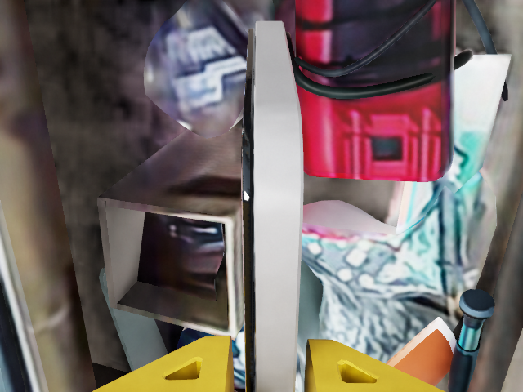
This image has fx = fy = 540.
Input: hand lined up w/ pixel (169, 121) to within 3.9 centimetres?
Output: No
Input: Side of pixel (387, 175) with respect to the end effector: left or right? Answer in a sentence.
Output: With respect to the fingers, pixel (387, 175) is located on the right.
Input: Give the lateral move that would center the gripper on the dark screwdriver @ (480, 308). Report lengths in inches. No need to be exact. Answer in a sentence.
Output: The side offset from the fingertips to the dark screwdriver @ (480, 308) works out to 5 inches to the right.
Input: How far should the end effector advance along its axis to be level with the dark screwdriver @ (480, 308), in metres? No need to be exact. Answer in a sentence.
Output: Depth-wise, along the approach, the dark screwdriver @ (480, 308) lies in front of the fingers by 0.15 metres.
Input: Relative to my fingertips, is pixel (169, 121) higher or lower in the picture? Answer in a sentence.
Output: In the picture, pixel (169, 121) appears higher than the fingertips.
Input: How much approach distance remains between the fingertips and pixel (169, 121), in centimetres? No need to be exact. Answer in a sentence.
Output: In the gripper's forward direction, the gap from the tips to pixel (169, 121) measures 25 centimetres.
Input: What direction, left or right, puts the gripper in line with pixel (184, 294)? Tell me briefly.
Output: Relative to the gripper, pixel (184, 294) is on the left.
